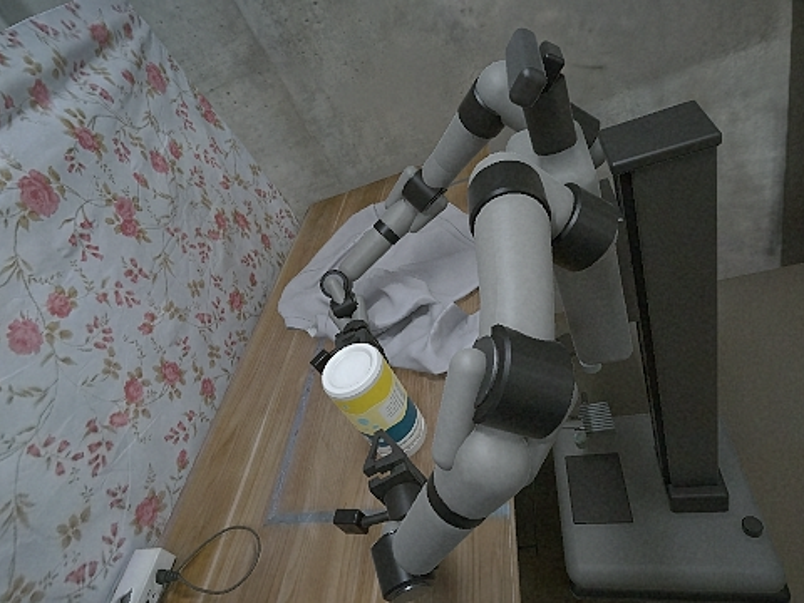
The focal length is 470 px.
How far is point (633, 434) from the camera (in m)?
1.39
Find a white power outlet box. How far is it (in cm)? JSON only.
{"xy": [139, 583], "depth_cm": 85.2}
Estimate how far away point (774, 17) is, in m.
1.27
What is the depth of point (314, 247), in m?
1.61
